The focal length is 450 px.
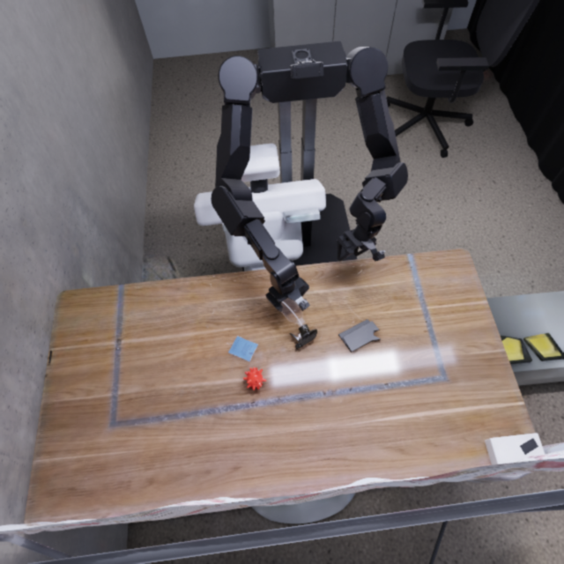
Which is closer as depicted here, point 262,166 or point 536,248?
point 262,166

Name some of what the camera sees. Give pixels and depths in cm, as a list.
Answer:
- light blue rectangle [248, 348]: 146.0 cm
- black spray cap [304, 334]: 145.1 cm
- black holder [357, 340]: 145.5 cm

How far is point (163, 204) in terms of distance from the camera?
9.425ft

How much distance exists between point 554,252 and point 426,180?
2.854ft

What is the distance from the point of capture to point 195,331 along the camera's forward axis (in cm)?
149.8

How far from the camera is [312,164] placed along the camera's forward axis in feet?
6.108

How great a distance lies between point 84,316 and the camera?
1.536m

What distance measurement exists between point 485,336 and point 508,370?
0.415ft

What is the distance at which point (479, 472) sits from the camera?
625 millimetres

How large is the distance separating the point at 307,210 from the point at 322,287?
1.204ft

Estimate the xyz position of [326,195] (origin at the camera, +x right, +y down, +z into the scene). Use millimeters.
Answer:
(256, -499, 2564)

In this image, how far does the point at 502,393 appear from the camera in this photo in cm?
137.3

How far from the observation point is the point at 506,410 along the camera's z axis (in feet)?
4.425

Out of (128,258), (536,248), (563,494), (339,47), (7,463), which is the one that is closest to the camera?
(563,494)

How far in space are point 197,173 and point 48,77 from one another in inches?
52.19

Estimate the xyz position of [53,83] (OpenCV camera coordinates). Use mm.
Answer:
(-893, -776, 1741)

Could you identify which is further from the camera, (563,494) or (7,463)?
(7,463)

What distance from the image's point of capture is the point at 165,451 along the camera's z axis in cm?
131.7
